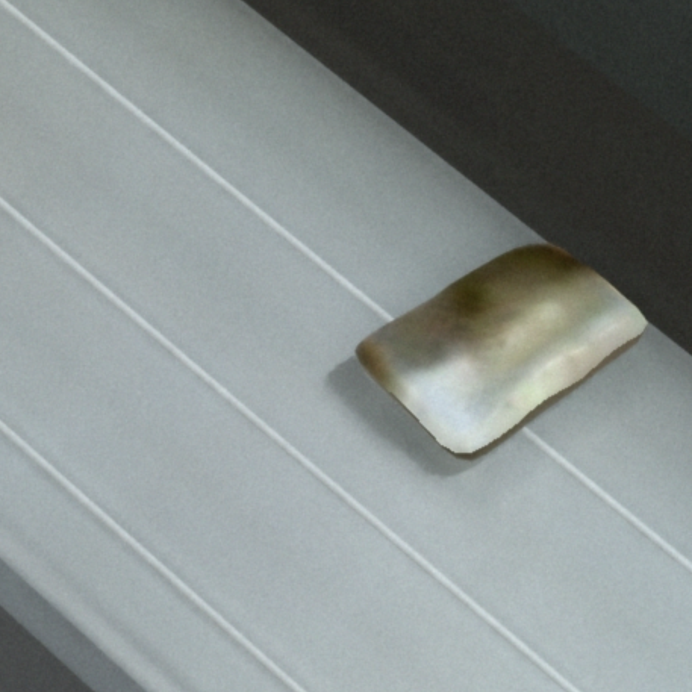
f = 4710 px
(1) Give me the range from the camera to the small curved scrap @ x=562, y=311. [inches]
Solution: That's 22.7 in.
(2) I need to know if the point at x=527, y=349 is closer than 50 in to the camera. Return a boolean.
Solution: true
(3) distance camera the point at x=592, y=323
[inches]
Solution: Maybe 22.6 in.
